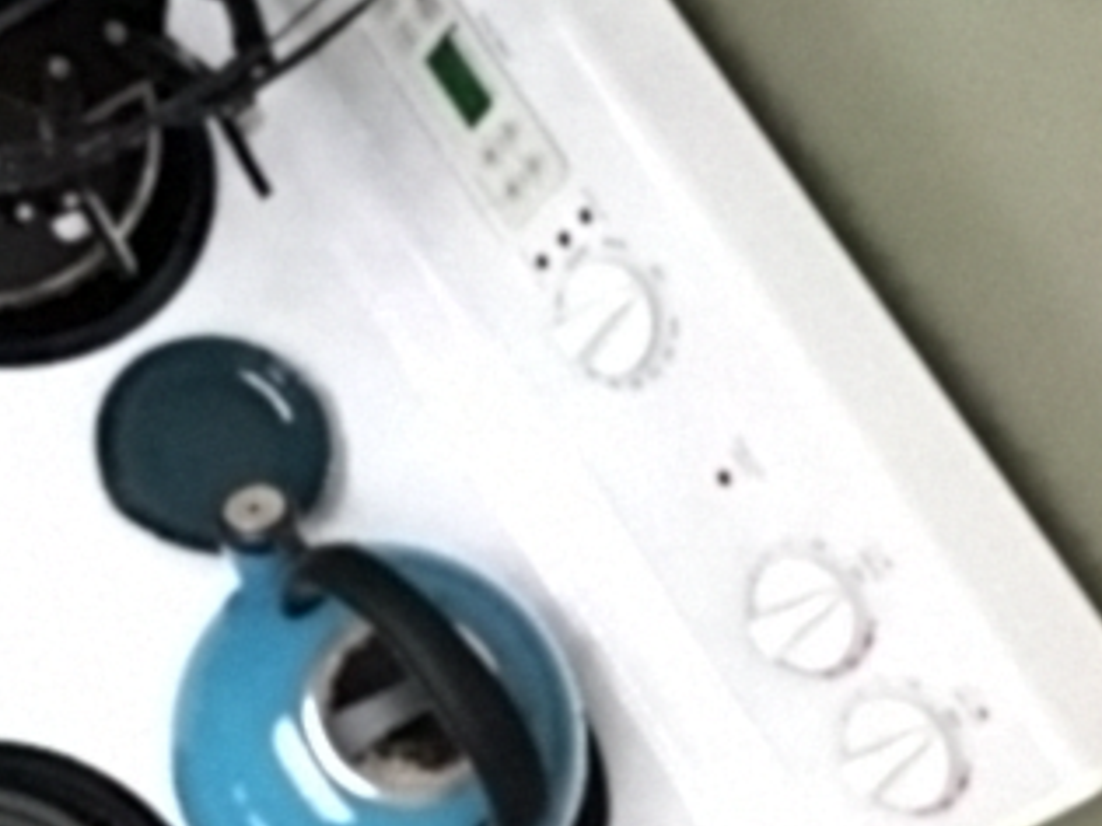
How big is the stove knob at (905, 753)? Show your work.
True size ≈ 4.8 cm
Endpoints: (847, 743), (950, 761)
Apparent size = √((950 - 847)² + (761 - 743)²) = 105 px
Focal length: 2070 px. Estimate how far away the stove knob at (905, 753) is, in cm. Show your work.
Depth = focal length · true size / apparent size = 2070 · 4.8 / 105 = 94.6 cm
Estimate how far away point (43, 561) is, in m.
1.06
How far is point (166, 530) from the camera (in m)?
1.07
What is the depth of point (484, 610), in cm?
96.9
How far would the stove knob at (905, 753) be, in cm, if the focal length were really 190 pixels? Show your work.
Depth = focal length · true size / apparent size = 190 · 4.8 / 105 = 8.7 cm
